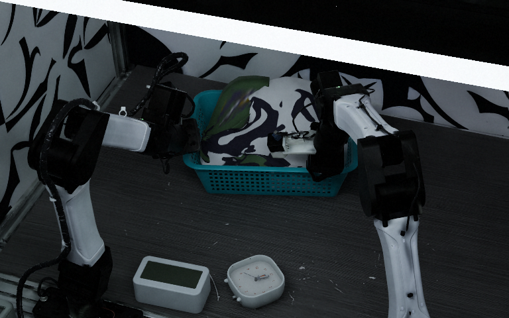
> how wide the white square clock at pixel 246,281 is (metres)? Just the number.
0.10
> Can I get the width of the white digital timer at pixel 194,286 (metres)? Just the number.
0.09
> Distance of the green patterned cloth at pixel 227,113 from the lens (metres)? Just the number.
2.15
